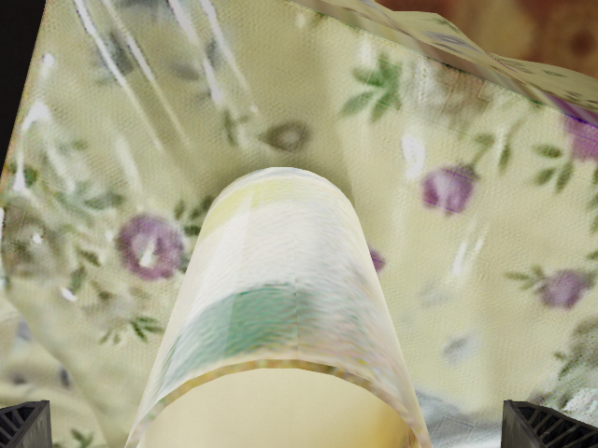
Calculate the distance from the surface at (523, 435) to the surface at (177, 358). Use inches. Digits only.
2.8
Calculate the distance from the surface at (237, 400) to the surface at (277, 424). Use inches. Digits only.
0.5
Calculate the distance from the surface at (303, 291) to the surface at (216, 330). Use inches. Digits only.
0.9
